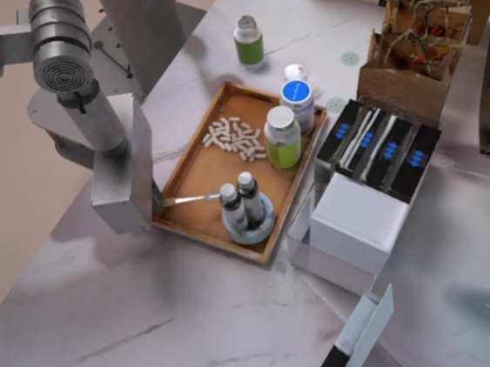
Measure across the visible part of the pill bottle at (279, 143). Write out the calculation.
Actual size ≈ 5.1 cm
Opposite edges: (266, 145), (300, 142)
Size in the image = √((300 − 266)² + (145 − 142)²) = 34 px
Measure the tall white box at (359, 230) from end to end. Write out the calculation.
Actual size ≈ 9.2 cm
Opposite edges: (315, 208), (392, 247)
Size in the image = √((392 − 315)² + (247 − 208)²) = 86 px
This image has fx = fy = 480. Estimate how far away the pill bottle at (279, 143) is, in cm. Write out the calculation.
Depth = focal length × actual size ÷ size in the image = 480 × 5.1 ÷ 34 = 72.0 cm
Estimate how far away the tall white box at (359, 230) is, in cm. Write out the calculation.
Depth = focal length × actual size ÷ size in the image = 480 × 9.2 ÷ 86 = 51.3 cm
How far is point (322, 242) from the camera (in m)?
0.57
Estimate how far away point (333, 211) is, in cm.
53.6
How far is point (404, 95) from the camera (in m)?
0.71
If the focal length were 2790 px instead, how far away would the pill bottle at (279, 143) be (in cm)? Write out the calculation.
Depth = focal length × actual size ÷ size in the image = 2790 × 5.1 ÷ 34 = 418.5 cm
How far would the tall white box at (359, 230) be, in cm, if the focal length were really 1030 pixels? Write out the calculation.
Depth = focal length × actual size ÷ size in the image = 1030 × 9.2 ÷ 86 = 110.2 cm
